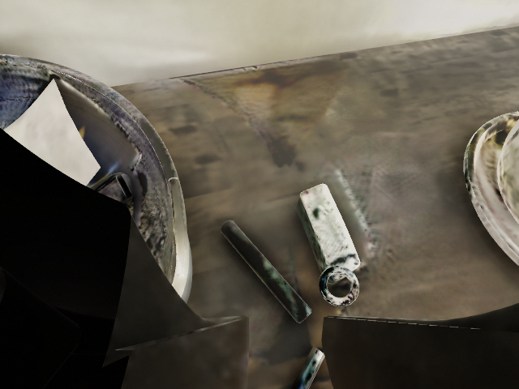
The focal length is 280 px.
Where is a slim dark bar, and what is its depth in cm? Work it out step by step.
Position in the image: (231, 230)
Edge pixels: (223, 223), (306, 318)
Apparent size = sqrt((306 - 223)^2 + (318 - 223)^2) = 126 px
True size: about 7.0 cm
Depth = focal length * true size / apparent size = 280 * 7.0 / 126 = 15.6 cm
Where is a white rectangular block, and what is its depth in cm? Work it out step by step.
Position in the image: (327, 241)
Edge pixels: (314, 186), (348, 305)
Apparent size = sqrt((348 - 314)^2 + (305 - 186)^2) = 124 px
True size: about 7.0 cm
Depth = focal length * true size / apparent size = 280 * 7.0 / 124 = 15.8 cm
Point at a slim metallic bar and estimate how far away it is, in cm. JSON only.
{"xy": [311, 371], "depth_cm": 13.8}
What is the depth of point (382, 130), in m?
0.231
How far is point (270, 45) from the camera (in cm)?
26.0
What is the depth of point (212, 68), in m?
0.262
